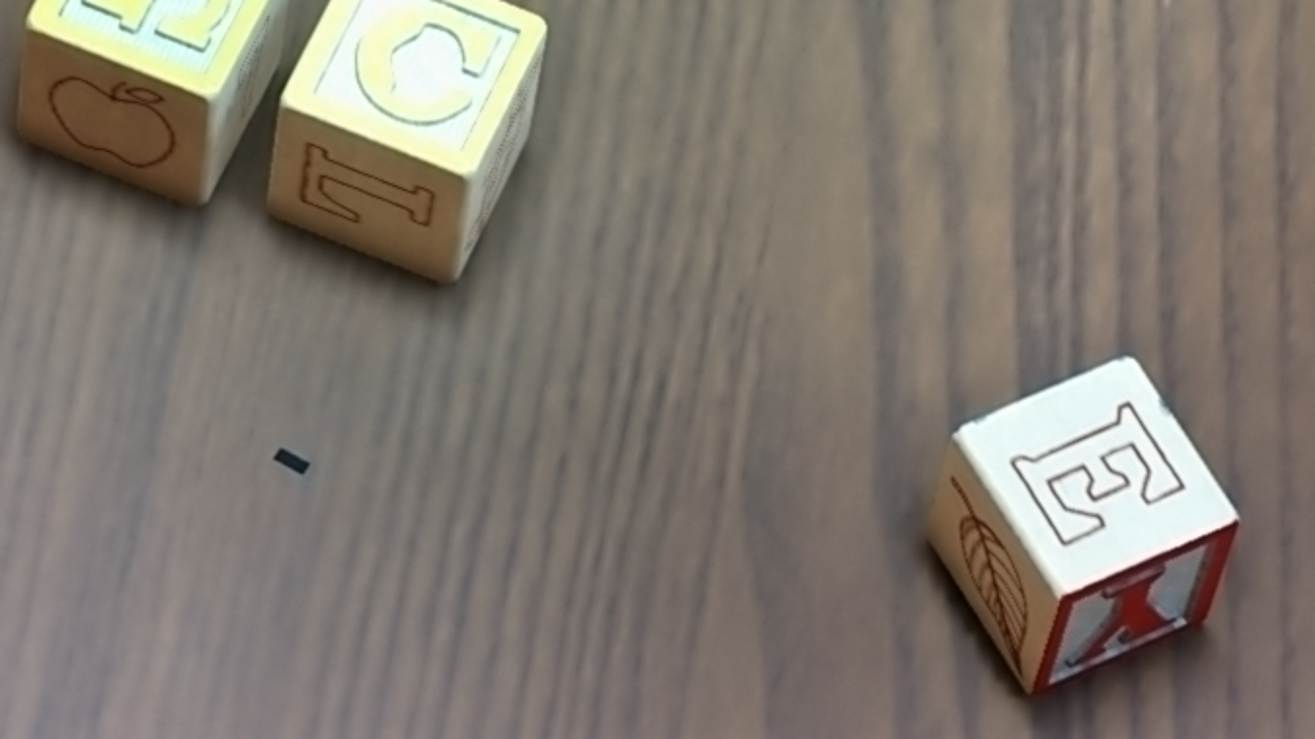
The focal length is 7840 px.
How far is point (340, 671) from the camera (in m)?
1.095
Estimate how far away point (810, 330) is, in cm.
113.4
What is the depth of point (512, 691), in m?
1.096
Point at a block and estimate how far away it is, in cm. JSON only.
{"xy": [1029, 531], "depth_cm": 108.3}
